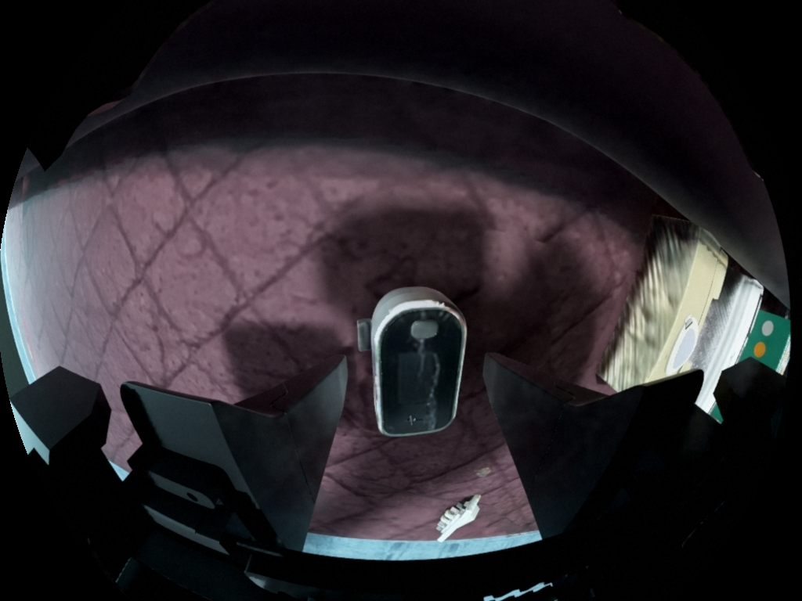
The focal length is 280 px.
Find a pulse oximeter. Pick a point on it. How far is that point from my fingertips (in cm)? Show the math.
Where the fingertips would meet: at (416, 367), depth ≈ 10.8 cm
Pulse oximeter: at (417, 379), depth ≈ 9.4 cm
Ahead = object depth - fingertip depth = 9.4 - 10.8 = -1.4 cm
Right of the fingertips ≈ 0.0 cm
Down from the fingertips ≈ 0.1 cm
Straight-line distance = sqrt(ahead^2 + right^2 + down^2) = sqrt((-1.4)^2 + 0.0^2 + 0.1^2) = 1.4 cm
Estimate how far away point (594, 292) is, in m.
0.119
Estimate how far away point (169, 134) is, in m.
0.083
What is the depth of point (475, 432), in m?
0.146
